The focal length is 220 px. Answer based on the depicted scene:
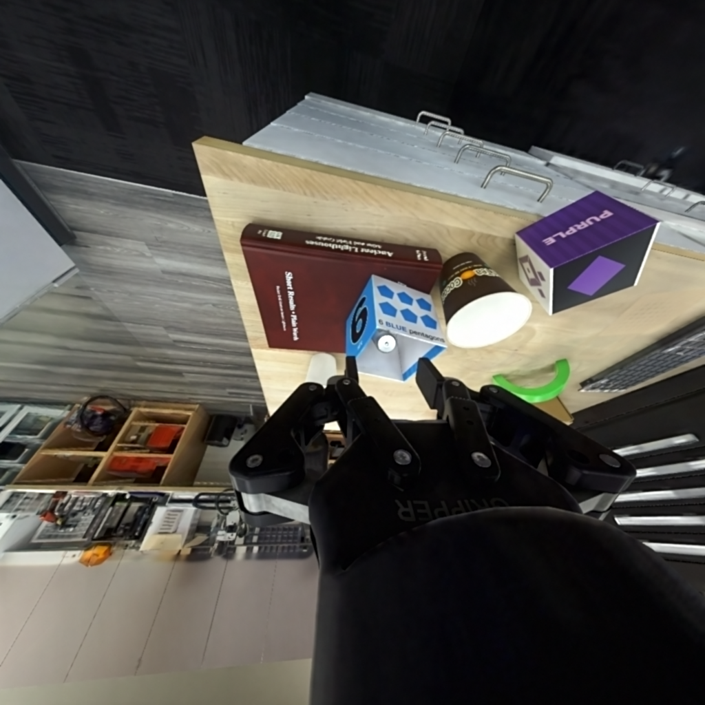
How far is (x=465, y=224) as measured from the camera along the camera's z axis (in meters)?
0.270

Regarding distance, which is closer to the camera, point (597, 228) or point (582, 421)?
point (597, 228)

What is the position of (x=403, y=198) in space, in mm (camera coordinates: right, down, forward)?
(57, -174, 249)

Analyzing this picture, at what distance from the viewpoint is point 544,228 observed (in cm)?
25.7

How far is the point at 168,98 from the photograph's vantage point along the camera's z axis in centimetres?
76.0

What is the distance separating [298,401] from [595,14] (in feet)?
4.447

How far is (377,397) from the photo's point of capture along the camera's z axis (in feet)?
2.130

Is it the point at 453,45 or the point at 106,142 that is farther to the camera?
the point at 106,142

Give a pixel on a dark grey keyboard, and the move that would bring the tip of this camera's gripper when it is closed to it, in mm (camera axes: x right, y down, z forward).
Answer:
(691, 339), offset (619, -35, 246)

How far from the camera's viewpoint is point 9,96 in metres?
0.754

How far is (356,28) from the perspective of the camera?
0.654 metres

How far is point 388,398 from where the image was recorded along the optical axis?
25.87 inches

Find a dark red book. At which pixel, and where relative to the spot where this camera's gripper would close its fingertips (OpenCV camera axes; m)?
(310, 277), offset (-0.080, -0.108, 0.111)

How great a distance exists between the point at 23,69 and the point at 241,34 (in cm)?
73.3

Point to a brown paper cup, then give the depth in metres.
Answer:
(488, 306), 0.303 metres

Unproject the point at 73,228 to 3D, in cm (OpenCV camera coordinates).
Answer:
(-139.2, -61.6, 109.2)

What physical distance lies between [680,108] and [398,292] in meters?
1.464

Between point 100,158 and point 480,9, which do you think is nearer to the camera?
point 480,9

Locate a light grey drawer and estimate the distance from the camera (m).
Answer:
(341, 104), 0.618 m

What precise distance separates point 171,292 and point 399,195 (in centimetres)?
167.9

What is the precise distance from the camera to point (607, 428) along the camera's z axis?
2.180ft
